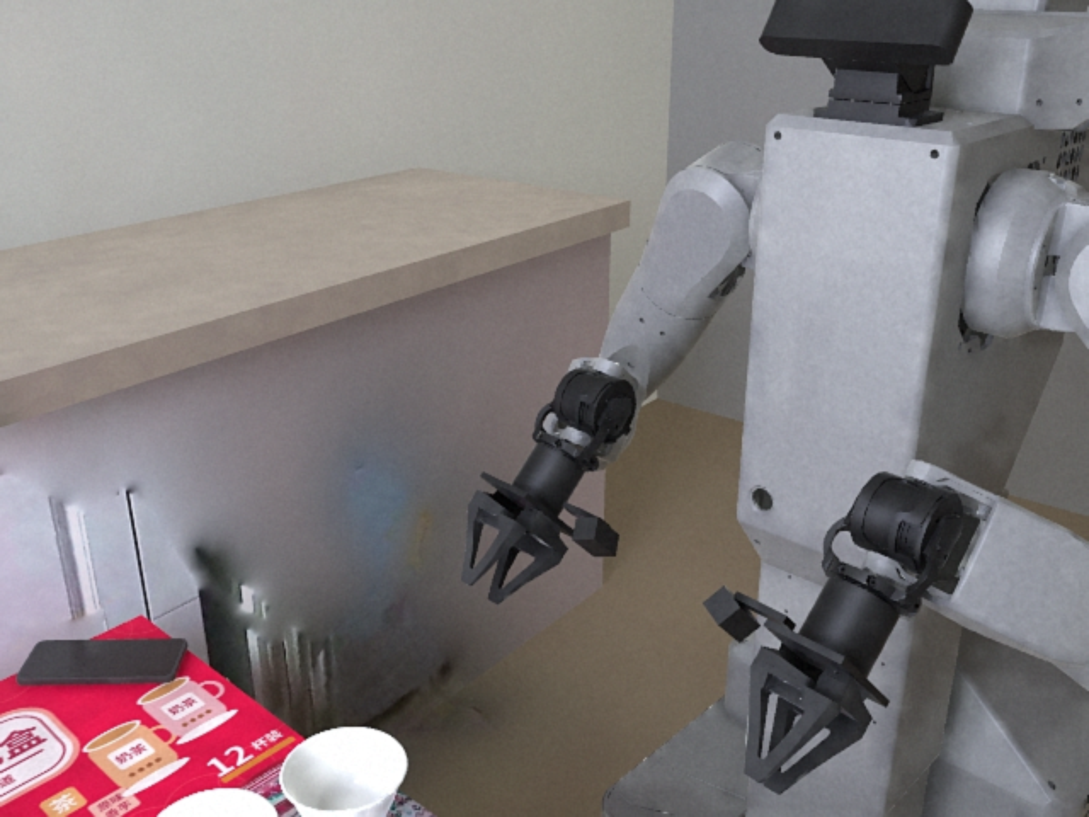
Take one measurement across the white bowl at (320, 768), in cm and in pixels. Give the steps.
Physical span ≈ 11.0 cm
Opposite edges: (281, 771), (406, 771)
Span in pixels = 406 − 281 = 125 px
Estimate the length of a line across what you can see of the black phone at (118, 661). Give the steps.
Physical span ≈ 16.8 cm
Opposite edges: (23, 663), (181, 660)
Span in pixels = √((181 − 23)² + (663 − 660)²) = 158 px
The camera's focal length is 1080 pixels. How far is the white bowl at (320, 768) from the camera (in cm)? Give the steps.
Distance = focal length × physical span ÷ span in pixels = 1080 × 11.0 ÷ 125 = 95.0 cm
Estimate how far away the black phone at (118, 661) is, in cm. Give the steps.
Distance = focal length × physical span ÷ span in pixels = 1080 × 16.8 ÷ 158 = 114.8 cm
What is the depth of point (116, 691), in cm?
114.7
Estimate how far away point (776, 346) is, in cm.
105.9
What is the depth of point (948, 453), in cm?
105.9
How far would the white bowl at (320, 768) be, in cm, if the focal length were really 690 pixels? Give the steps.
Distance = focal length × physical span ÷ span in pixels = 690 × 11.0 ÷ 125 = 60.7 cm
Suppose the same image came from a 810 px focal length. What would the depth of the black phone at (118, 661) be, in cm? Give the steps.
Distance = focal length × physical span ÷ span in pixels = 810 × 16.8 ÷ 158 = 86.1 cm
